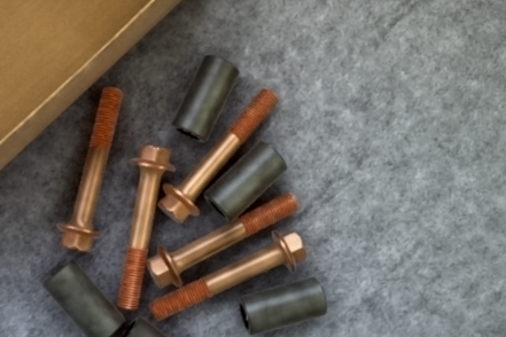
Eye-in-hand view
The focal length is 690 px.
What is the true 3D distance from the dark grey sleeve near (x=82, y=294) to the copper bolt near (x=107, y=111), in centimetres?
It's about 8.0 cm.
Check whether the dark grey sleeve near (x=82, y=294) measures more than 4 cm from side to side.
No
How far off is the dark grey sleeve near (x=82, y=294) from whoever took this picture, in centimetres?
Approximately 29.4 cm.
